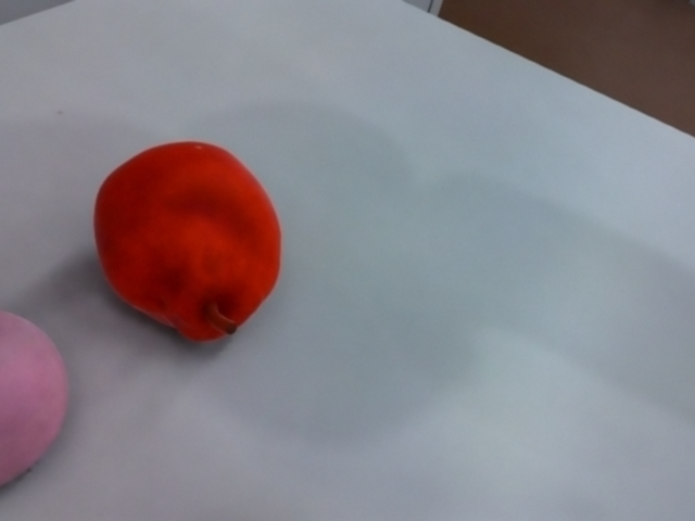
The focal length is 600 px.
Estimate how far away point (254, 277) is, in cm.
26.0
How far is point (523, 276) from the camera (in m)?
0.360
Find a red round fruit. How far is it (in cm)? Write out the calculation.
Position in the image: (216, 215)
Endpoints: (117, 167), (258, 307)
Apparent size = √((258 − 117)² + (307 − 167)²) = 199 px
True size ≈ 8.4 cm
Distance = focal length × true size ÷ apparent size = 600 × 8.4 ÷ 199 = 25.3 cm
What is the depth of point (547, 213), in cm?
40.8
